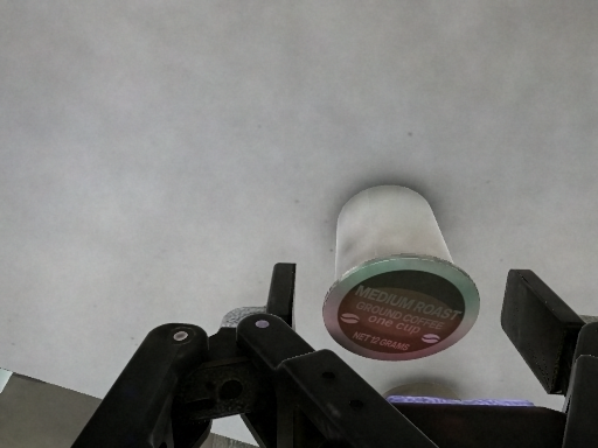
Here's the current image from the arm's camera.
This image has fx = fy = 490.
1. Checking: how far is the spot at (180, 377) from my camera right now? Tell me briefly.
Somewhere near 103 millimeters.
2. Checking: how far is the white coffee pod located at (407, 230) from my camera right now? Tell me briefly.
Somewhere near 158 millimeters.
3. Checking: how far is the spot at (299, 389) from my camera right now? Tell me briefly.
Somewhere near 90 millimeters.
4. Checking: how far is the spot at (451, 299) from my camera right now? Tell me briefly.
Somewhere near 151 millimeters.
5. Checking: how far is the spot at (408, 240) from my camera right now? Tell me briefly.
Somewhere near 154 millimeters.
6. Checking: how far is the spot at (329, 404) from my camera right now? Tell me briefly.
Somewhere near 84 millimeters.
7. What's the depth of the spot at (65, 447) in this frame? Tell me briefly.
Around 613 millimeters.
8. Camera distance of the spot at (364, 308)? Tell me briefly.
Looks like 155 millimeters.
